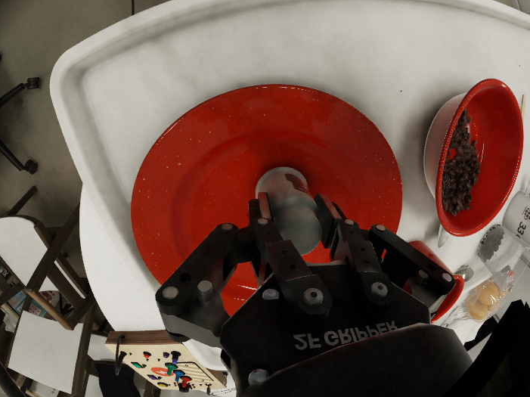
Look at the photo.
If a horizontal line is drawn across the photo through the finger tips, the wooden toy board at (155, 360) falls below it.
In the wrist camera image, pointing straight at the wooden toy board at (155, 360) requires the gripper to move down.
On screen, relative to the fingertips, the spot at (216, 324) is lower.
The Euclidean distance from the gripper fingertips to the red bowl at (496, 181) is 269 millimetres.
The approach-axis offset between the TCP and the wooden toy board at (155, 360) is 19 millimetres.
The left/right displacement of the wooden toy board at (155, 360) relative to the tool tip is 172 millimetres to the left.
